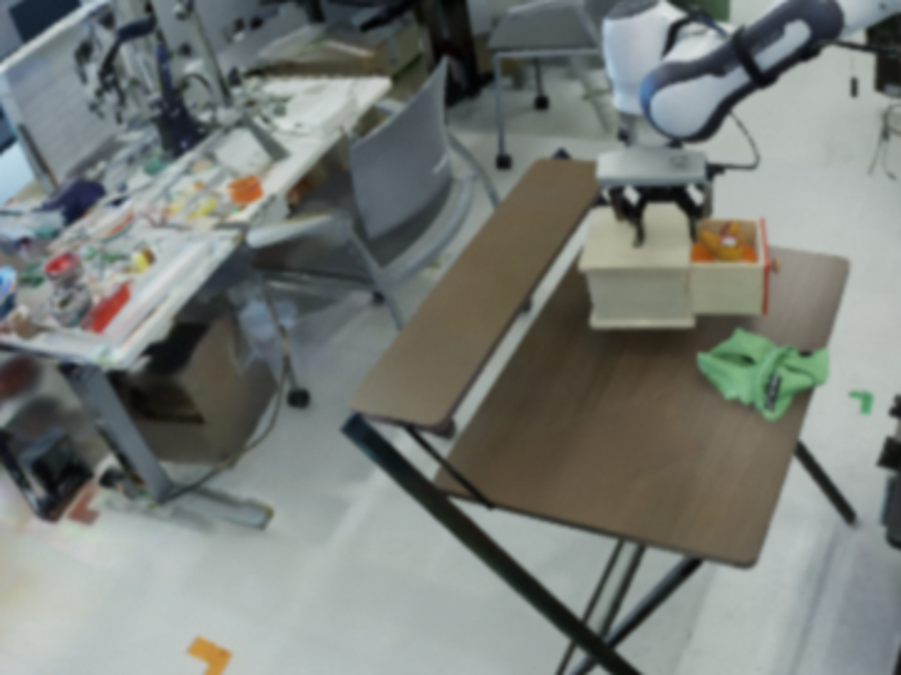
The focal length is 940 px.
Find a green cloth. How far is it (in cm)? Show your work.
Pixel: (745, 373)
Endpoints: (697, 361), (806, 387)
Span in the image = √((806 − 697)² + (387 − 361)²) = 112 px
Actual span ≈ 15.6 cm
Depth = focal length × actual span ÷ span in the image = 940 × 15.6 ÷ 112 = 130.9 cm
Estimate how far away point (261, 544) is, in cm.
216.5
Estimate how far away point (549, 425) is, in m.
1.300
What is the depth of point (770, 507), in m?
1.147
